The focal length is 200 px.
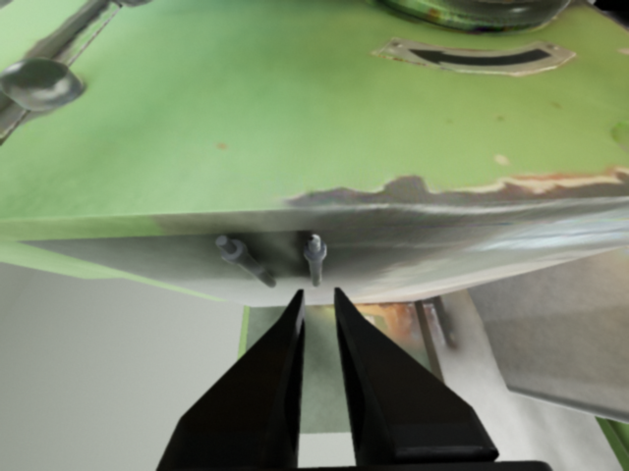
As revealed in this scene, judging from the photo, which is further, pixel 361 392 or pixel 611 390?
pixel 611 390

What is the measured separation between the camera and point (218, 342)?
1.686 metres

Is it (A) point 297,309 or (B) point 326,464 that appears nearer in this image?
(A) point 297,309

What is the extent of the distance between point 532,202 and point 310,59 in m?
0.097

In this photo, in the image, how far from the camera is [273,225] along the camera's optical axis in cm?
6.2

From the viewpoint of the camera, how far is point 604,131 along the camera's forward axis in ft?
0.211

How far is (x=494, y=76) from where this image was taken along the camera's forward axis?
0.257ft

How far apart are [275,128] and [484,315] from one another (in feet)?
1.103

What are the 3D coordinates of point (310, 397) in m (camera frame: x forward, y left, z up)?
(0.259, 0.006, -0.213)

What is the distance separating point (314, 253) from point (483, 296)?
298mm

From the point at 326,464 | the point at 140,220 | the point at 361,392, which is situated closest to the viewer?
the point at 140,220

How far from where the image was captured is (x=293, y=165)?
61 mm

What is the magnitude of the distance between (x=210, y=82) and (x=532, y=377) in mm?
356

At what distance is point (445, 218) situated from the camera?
0.203 ft

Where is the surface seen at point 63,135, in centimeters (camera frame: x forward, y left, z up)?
(6.8, 8.7, 3.4)

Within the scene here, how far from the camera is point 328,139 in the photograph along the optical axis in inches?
2.56

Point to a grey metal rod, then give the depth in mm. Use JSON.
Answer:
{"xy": [228, 253], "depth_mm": 70}

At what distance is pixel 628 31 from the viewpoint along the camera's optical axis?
91 mm
